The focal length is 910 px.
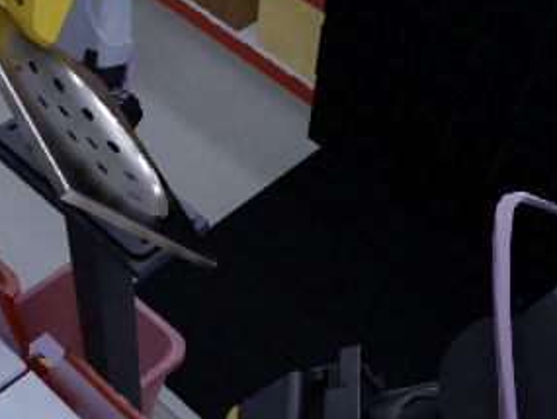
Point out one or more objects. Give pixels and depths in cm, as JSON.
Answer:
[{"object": "drain cover", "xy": [14, 87], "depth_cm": 26.6}]

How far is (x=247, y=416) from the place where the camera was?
0.459m

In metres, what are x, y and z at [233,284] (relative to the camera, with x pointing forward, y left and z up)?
(2.050, 0.100, -0.168)

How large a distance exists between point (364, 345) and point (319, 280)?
7.56 inches

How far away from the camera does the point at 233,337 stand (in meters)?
1.959

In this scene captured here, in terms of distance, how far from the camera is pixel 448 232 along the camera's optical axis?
2.188 m

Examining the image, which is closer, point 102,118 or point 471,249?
point 102,118

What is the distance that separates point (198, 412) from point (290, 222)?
0.542 m

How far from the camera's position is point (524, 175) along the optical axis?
1.867 m

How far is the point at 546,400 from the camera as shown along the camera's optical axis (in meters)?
0.338

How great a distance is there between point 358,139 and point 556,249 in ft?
1.828

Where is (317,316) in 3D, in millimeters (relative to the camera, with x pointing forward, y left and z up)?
(2011, -86, -235)

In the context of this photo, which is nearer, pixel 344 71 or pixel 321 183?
pixel 344 71

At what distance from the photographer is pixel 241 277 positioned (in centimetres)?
206.6

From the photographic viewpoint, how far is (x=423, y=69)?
191.3cm

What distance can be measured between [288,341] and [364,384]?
152.7cm

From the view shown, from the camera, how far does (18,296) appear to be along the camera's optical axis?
5.517ft

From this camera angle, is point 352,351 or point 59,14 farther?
point 352,351
